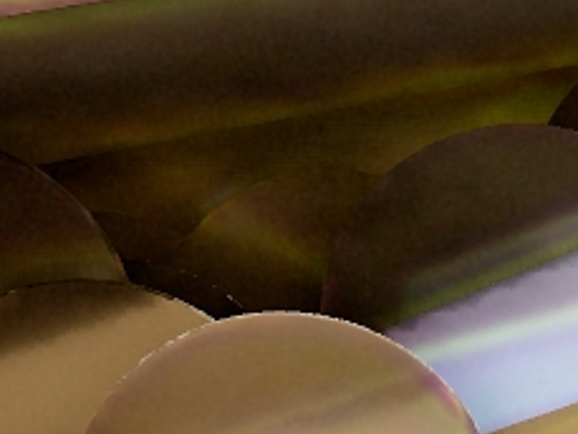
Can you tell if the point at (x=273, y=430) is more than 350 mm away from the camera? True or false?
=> False.
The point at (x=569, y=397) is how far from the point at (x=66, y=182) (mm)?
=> 89
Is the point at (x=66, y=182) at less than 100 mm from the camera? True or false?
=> False.
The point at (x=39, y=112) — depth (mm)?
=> 192
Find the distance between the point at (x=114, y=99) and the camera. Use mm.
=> 194
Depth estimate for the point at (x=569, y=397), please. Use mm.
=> 199
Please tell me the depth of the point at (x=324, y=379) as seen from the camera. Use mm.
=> 186
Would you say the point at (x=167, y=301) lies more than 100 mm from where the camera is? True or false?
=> True.
